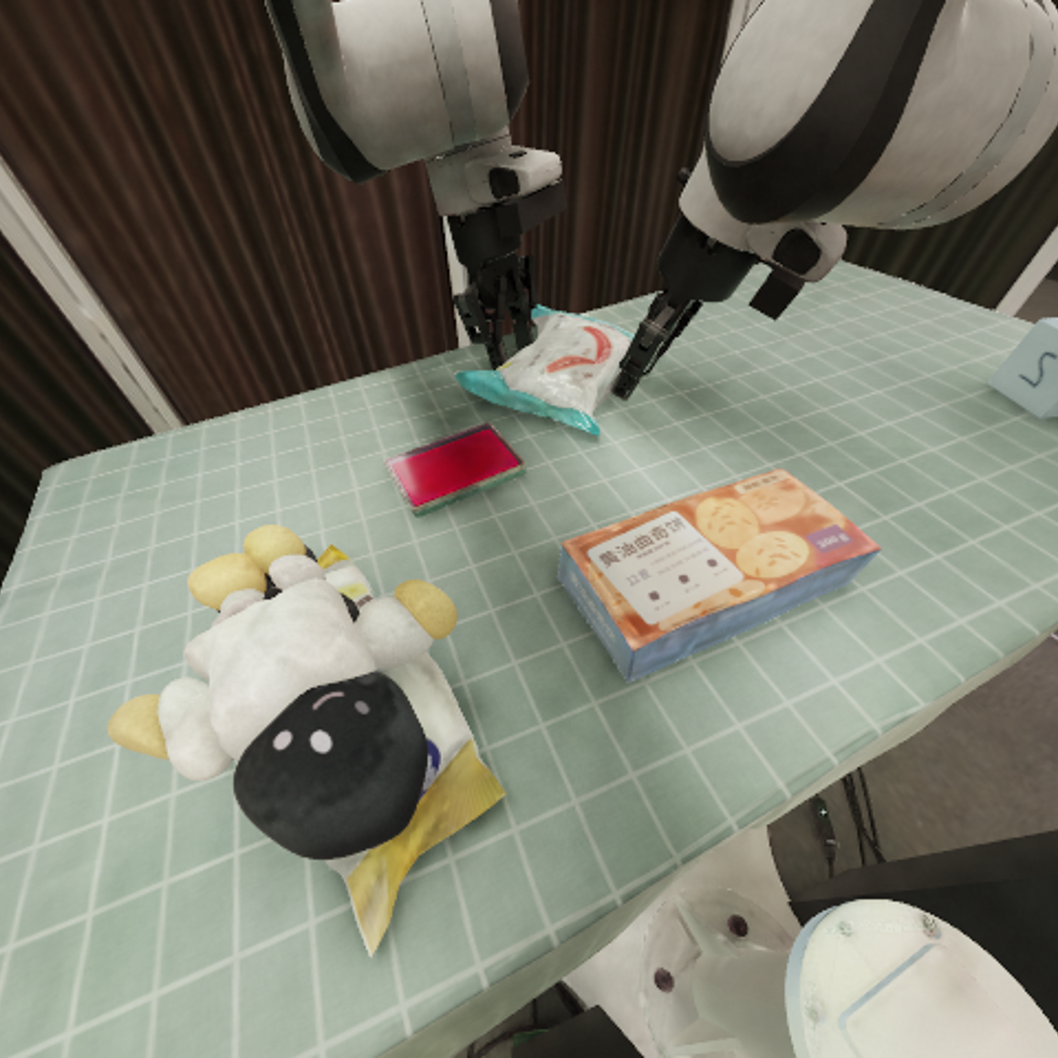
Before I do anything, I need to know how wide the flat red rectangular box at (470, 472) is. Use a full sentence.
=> The real width of the flat red rectangular box at (470, 472) is about 121 mm.
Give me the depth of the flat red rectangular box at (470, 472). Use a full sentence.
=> The distance between the lens and the flat red rectangular box at (470, 472) is 444 mm.
